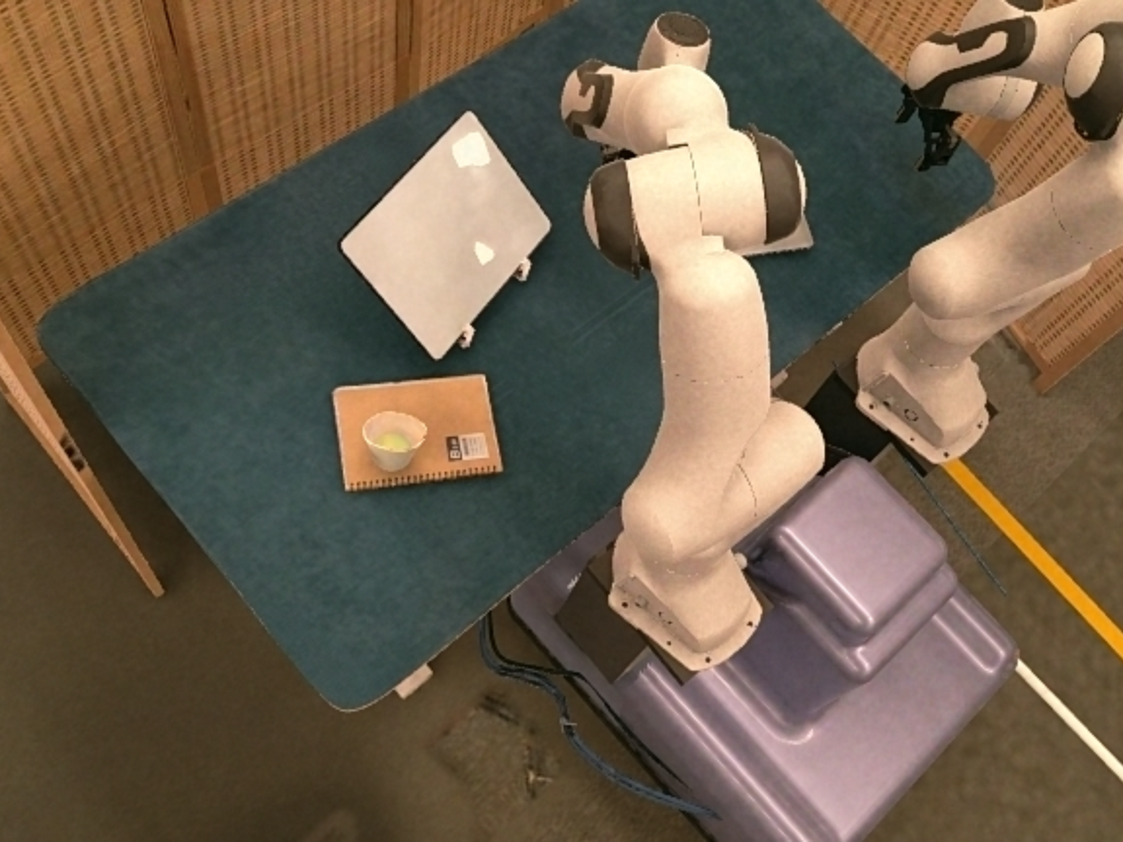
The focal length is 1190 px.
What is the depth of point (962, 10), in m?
2.349
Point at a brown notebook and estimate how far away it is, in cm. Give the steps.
Pixel: (455, 421)
Edge pixels: (339, 440), (492, 421)
Size in pixels = sqrt((492 - 339)^2 + (440 - 421)^2) = 154 px
Actual size: about 21.2 cm
Distance from the camera = focal length * actual size / size in pixels = 1190 * 21.2 / 154 = 163.8 cm
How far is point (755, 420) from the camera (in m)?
1.221
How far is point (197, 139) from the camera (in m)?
2.167
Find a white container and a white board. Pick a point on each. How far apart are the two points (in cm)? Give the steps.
White container: at (387, 427), depth: about 161.5 cm
White board: at (457, 191), depth: about 166.9 cm
Difference across the image: about 34.2 cm
Depth difference = 166.9 - 161.5 = 5.4 cm
Total distance = sqrt(difference across the image^2 + depth difference^2) = sqrt(34.2^2 + 5.4^2) = 34.6 cm
